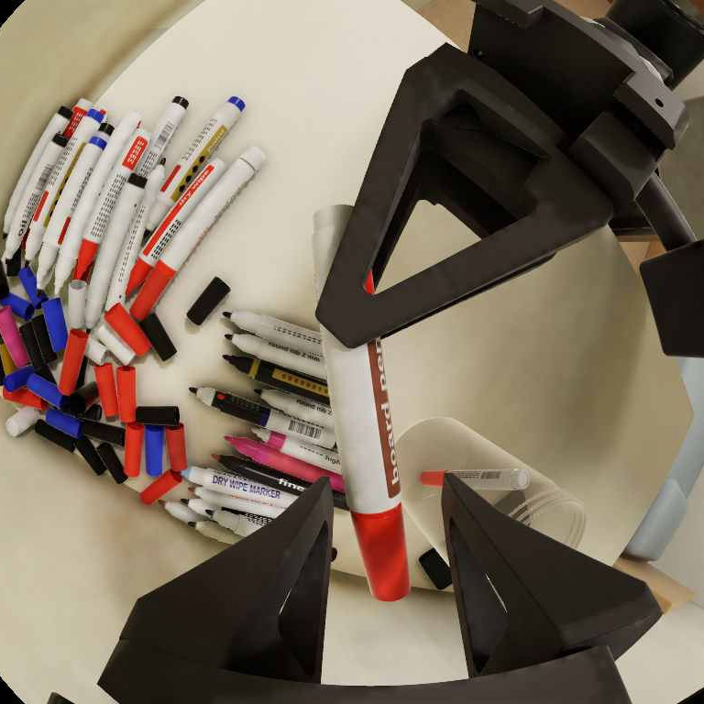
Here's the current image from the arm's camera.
[request] How far should the hand move laterally to line up with the white marker @ (x=239, y=170)? Reply in plain English.
[reply] Taken left-right from the claw, the white marker @ (x=239, y=170) is located 0.106 m left.
[request] Which way in the onboard image, up or down, gets the tool pointing at the white marker @ (x=239, y=170)? Reply in plain English.
[reply] To point straight at the white marker @ (x=239, y=170), the robot's hand shifts in its camera picture up.
[request] Using the camera on my hand, how far up or down is the point at (x=118, y=243) from where I point? Reply in plain English.
[reply] The gripper's vertical error to the point at (x=118, y=243), expressed in its own frame, is 0.088 m up.
[request] How far do the fingertips need to slide left or right to match up with the point at (x=118, y=243)? Reply in plain English.
[reply] The TCP must translate sideways to align with the point at (x=118, y=243), by 0.192 m left.
[request] how far from the marker @ (x=294, y=451) are the gripper tips right now
Reply in plain English.
[reply] The separation between the fingertips and the marker @ (x=294, y=451) measures 0.191 m.
[request] Euclidean distance, fingertips → the point at (x=124, y=246)? Reply in plain English.
[reply] Distance from the fingertips to the point at (x=124, y=246): 0.251 m.
[request] how far from the point at (x=147, y=458) are the gripper tips right now
Reply in plain English.
[reply] From the fingertips, the distance to the point at (x=147, y=458) comes to 0.239 m.
